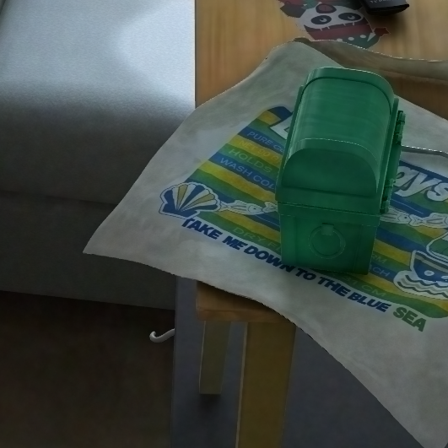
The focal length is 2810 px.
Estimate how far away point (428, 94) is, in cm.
228.7
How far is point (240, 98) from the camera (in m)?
2.24
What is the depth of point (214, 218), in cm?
211.7
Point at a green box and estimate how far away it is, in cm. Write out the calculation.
Location: (353, 140)
Edges: (315, 269), (361, 70)
Span in pixels = sqrt((361 - 315)^2 + (269 - 70)^2) = 204 px
Real span: about 15.6 cm
Distance = focal length * real span / span in pixels = 2810 * 15.6 / 204 = 214.9 cm
